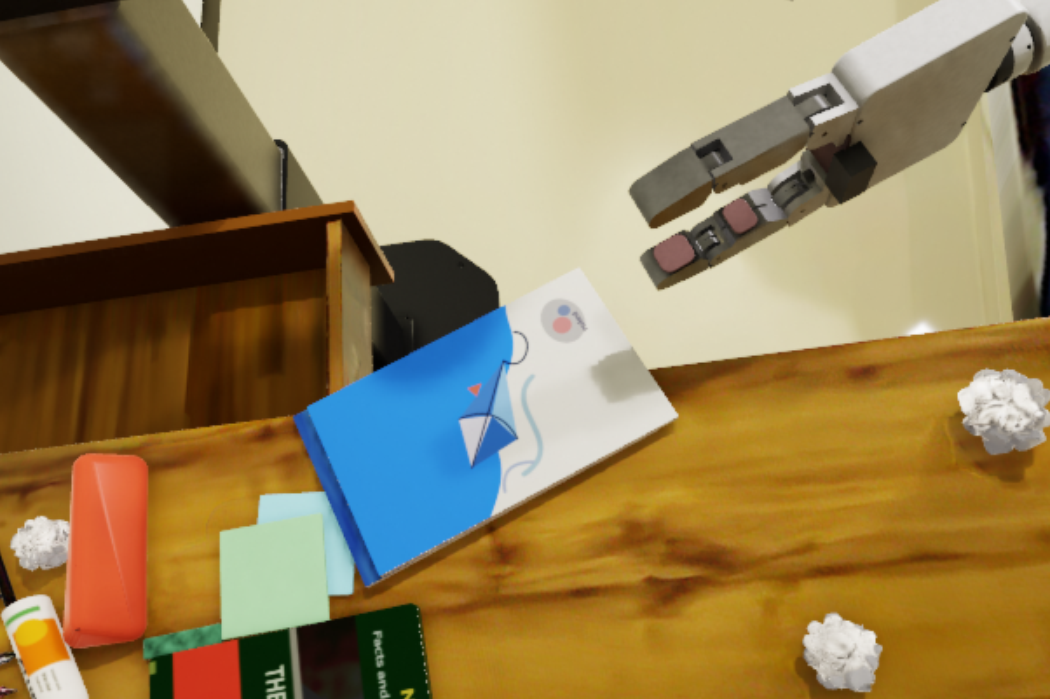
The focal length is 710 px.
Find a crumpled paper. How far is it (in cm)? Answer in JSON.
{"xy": [1000, 408], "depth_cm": 56.2}
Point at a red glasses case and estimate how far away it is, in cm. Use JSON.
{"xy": [98, 544], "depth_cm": 61.8}
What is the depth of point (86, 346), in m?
0.876
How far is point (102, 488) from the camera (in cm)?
63.3
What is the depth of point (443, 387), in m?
0.661
